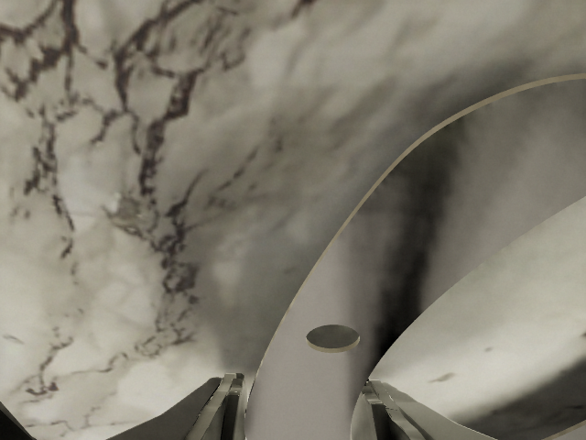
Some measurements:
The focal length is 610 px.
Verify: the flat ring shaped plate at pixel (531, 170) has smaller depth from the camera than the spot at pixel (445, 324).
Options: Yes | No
Yes
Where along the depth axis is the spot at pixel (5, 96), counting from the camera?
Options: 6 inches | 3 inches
3 inches
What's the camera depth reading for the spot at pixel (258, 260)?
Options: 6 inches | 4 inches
4 inches
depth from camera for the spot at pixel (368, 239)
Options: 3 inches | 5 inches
3 inches
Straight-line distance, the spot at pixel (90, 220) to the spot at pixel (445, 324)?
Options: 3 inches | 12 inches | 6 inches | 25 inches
3 inches
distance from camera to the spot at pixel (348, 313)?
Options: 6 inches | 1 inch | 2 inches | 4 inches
4 inches
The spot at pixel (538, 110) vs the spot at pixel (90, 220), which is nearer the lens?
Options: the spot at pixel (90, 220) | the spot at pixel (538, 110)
the spot at pixel (538, 110)
